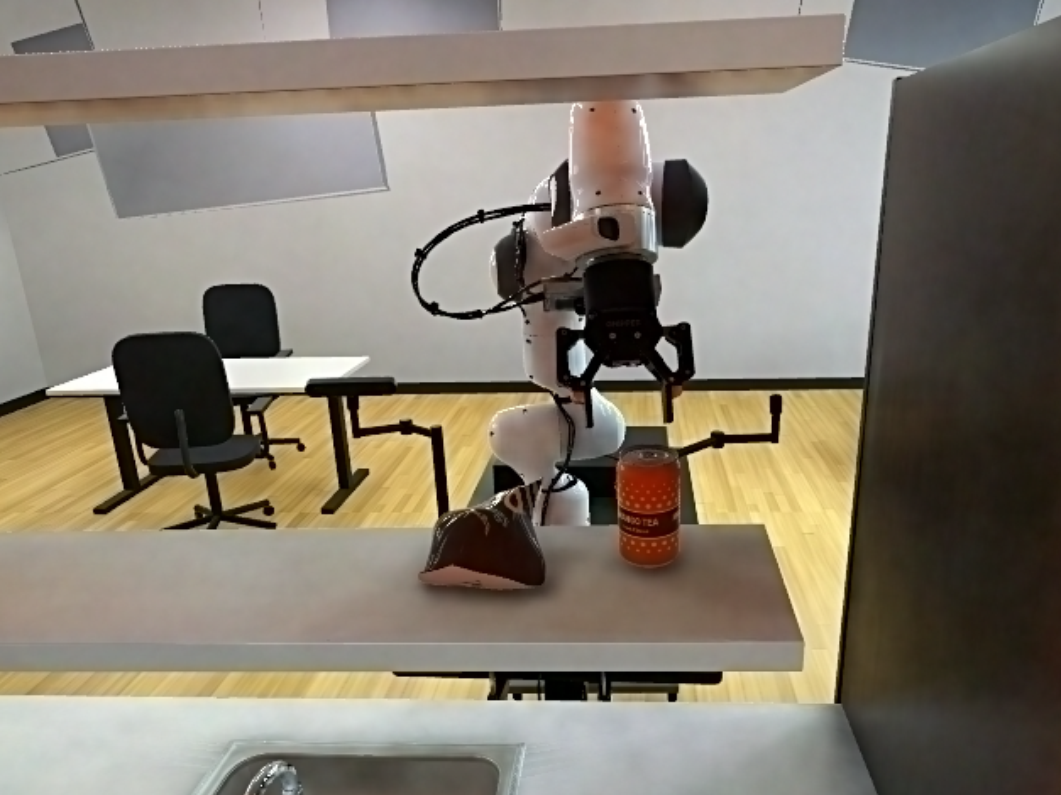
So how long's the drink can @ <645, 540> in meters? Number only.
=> 0.115
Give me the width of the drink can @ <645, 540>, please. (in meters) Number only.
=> 0.056
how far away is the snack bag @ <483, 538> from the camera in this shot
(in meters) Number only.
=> 0.725
